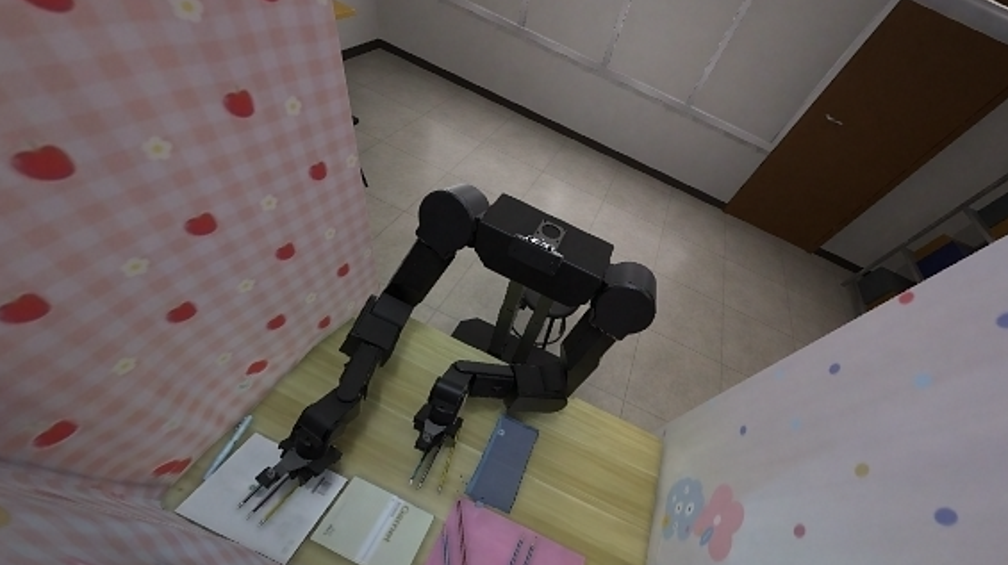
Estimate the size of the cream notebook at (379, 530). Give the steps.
Real size ≈ 20.9 cm
Edge pixels: (332, 506), (417, 550)
Apparent size = √((417 − 332)² + (550 − 506)²) = 96 px
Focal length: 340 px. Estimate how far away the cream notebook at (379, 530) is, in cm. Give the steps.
Distance = focal length × real size / apparent size = 340 × 20.9 / 96 = 74.0 cm
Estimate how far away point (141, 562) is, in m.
0.382
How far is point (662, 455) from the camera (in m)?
1.008
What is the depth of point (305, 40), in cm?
51.7
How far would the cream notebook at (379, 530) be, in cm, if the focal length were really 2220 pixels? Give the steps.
Distance = focal length × real size / apparent size = 2220 × 20.9 / 96 = 483.3 cm
